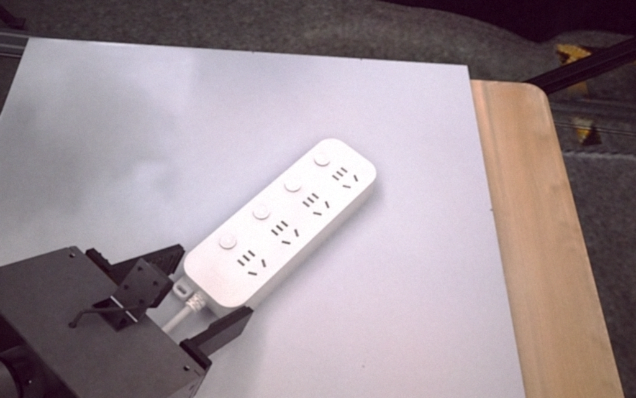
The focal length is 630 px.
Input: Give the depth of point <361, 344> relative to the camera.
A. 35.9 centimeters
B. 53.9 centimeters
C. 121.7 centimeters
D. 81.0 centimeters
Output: B. 53.9 centimeters
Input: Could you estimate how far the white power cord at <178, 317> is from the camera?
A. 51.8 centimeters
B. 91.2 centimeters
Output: A. 51.8 centimeters
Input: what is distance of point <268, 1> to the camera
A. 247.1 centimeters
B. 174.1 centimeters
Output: B. 174.1 centimeters
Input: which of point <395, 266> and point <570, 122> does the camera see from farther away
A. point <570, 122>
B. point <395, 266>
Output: A. point <570, 122>
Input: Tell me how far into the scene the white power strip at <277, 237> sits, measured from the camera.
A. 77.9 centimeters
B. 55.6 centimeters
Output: B. 55.6 centimeters
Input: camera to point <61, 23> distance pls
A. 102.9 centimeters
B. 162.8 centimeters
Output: B. 162.8 centimeters
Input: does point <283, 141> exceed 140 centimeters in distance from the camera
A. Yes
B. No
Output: B. No
